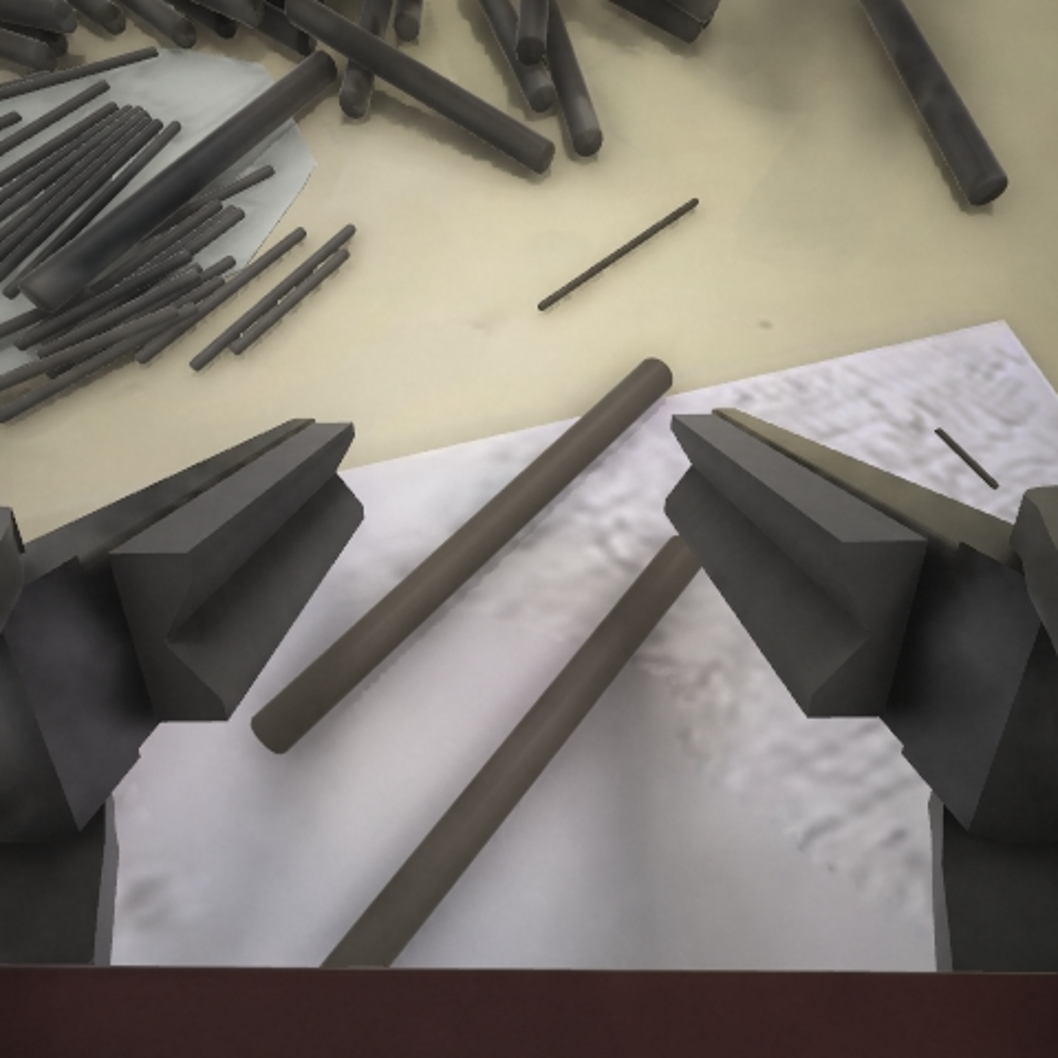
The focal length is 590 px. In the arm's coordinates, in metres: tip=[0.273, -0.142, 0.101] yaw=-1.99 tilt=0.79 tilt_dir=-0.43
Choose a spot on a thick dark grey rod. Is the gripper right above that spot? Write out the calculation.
Thick dark grey rod: at (49, 278)
Spot straight below the gripper: (513, 518)
Gap right in the picture ≈ -0.139 m
Gap up in the picture ≈ 0.081 m
Picture right, in the arm's axes = (cos(yaw), sin(yaw)) = (cos(-1.99), sin(-1.99)) = (-0.407, -0.913)
Picture up, in the arm's axes = (-sin(yaw), cos(yaw)) = (0.913, -0.407)
Move = gap right * picture right + gap up * picture up = -0.139 * (-0.407, -0.913) + 0.081 * (0.913, -0.407) = (0.131, 0.094) m
New position = tip + move = (0.273, -0.142) + (0.131, 0.094) = (0.404, -0.048) m
Length of the move = sqrt(0.131^2 + 0.094^2) = 0.161 m
Lined up (within 0.02 m)? 0.161 >= 0.02, so no
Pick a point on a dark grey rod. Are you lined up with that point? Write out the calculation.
Dark grey rod: at (948, 131)
Spot straight below the gripper: (513, 518)
Gap right in the picture ≈ 0.152 m
Gap up in the picture ≈ 0.146 m
Picture right, in the arm's axes = (cos(yaw), sin(yaw)) = (cos(-1.99), sin(-1.99)) = (-0.407, -0.913)
Picture up, in the arm's axes = (-sin(yaw), cos(yaw)) = (0.913, -0.407)
Move = gap right * picture right + gap up * picture up = 0.152 * (-0.407, -0.913) + 0.146 * (0.913, -0.407) = (0.071, -0.198) m
New position = tip + move = (0.273, -0.142) + (0.071, -0.198) = (0.344, -0.340) m
Length of the move = sqrt(0.071^2 + (-0.198)^2) = 0.210 m
Lined up (within 0.02 m)? 0.210 >= 0.02, so no
